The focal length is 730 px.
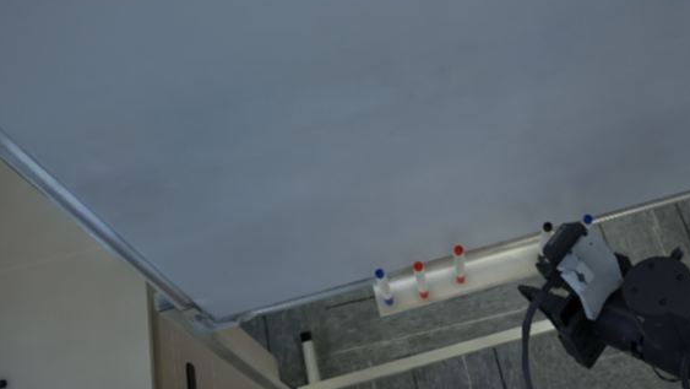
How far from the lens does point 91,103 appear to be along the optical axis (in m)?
0.49

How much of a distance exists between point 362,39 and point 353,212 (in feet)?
0.84

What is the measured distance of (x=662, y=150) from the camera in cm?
74.2

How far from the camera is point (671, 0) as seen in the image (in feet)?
1.72

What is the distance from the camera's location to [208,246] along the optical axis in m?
0.71

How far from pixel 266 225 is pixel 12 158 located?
9.59 inches

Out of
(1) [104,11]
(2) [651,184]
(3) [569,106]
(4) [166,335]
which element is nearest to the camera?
(1) [104,11]

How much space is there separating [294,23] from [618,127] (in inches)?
14.31

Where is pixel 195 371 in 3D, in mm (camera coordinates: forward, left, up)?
(1090, 218, -258)

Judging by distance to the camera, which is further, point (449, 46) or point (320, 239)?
point (320, 239)

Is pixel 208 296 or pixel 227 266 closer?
pixel 227 266

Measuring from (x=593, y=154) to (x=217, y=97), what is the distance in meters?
0.39

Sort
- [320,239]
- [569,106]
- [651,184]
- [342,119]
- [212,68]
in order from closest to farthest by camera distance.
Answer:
[212,68], [342,119], [569,106], [320,239], [651,184]

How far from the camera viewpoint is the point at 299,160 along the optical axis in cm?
61.1

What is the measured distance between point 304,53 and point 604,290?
0.37 m

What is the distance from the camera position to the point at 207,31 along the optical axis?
456 millimetres

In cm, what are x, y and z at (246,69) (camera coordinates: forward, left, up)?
(49.6, 6.6, 8.5)

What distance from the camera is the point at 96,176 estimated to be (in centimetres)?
57.0

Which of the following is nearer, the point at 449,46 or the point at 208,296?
the point at 449,46

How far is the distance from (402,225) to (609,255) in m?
0.21

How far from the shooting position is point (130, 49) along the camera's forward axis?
0.46 meters

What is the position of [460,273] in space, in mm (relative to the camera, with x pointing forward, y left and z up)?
(839, -134, -91)

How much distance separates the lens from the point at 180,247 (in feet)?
2.30
